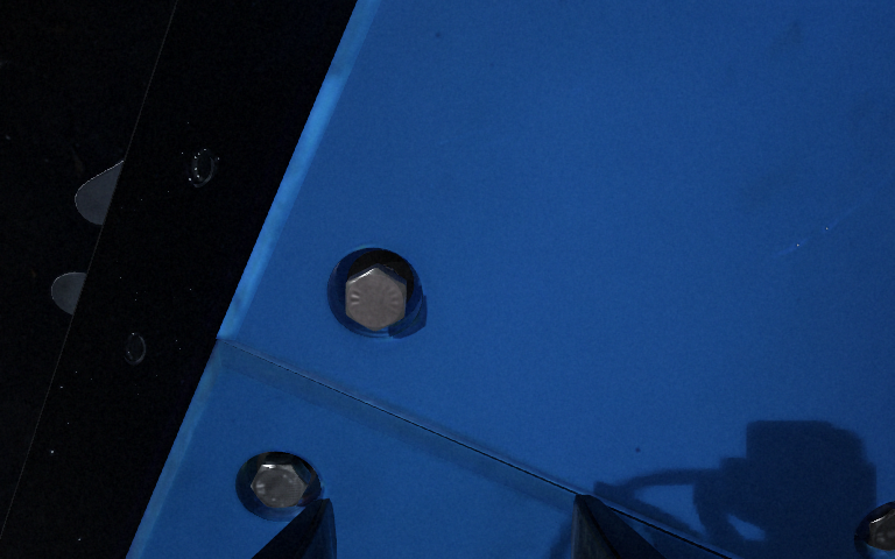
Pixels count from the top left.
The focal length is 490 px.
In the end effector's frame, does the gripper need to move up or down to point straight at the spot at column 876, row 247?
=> The gripper should go up.
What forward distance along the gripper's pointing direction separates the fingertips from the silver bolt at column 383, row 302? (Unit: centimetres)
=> Roughly 11.3 cm.
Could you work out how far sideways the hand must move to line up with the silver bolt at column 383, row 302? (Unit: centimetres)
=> It's 2.5 cm to the left.
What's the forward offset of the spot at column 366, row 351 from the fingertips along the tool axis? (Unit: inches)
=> 4.9 in along the approach axis.
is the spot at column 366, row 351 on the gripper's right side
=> No
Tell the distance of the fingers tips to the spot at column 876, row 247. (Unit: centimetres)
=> Distance is 22.5 cm.
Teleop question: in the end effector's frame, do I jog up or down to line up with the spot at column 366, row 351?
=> The gripper should go down.
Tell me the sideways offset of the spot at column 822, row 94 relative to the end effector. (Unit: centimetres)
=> Something like 14.6 cm to the right.
